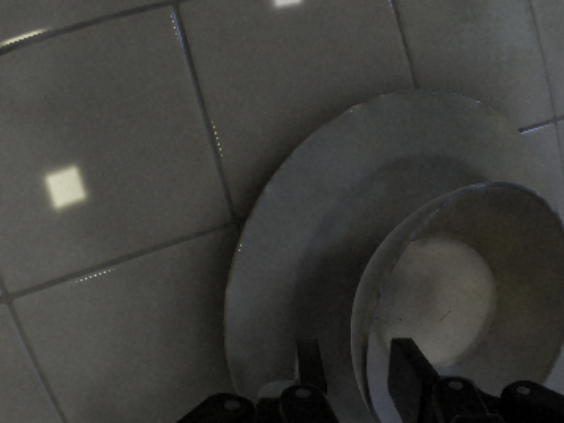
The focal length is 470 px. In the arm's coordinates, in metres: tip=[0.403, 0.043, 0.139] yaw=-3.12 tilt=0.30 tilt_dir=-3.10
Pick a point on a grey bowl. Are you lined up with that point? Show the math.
Grey bowl: at (528, 248)
Going straight down, the gripper lands at: (297, 317)
Error right in the picture ≈ 0.114 m
Error up in the picture ≈ 0.031 m
Picture right, in the arm's axes = (cos(yaw), sin(yaw)) = (cos(-3.12), sin(-3.12)) = (-1.000, -0.022)
Picture up, in the arm's axes = (-sin(yaw), cos(yaw)) = (0.022, -1.000)
Move = error right × picture right + error up × picture up = 0.114 × (-1.000, -0.022) + 0.031 × (0.022, -1.000) = (-0.113, -0.034) m
New position = tip + move = (0.403, 0.043) + (-0.113, -0.034) = (0.290, 0.009) m
Length of the move = √((-0.113)² + (-0.034)²) = 0.118 m
Lined up (within 0.02 m)? 0.118 ≥ 0.02, so no
